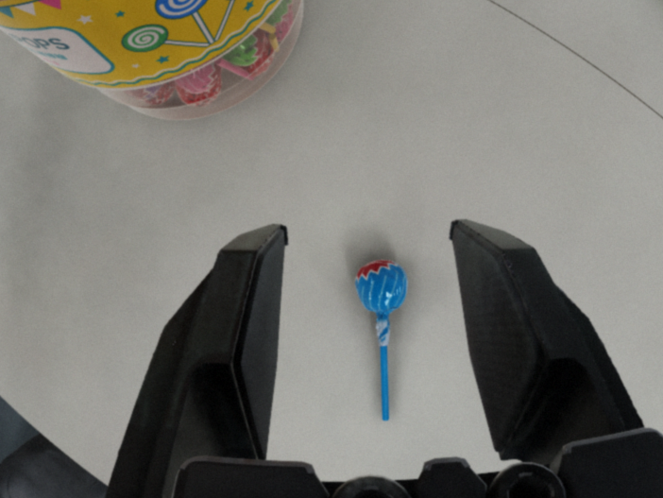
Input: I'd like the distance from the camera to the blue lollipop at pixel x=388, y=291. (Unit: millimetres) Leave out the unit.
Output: 222
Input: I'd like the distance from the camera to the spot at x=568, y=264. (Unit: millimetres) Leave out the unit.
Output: 244
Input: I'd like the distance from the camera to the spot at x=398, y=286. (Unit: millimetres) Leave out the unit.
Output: 224
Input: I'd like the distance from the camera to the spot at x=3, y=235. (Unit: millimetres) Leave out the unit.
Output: 258
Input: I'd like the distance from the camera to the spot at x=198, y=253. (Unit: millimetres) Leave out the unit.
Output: 252
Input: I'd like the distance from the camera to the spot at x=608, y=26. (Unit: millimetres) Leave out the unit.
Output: 247
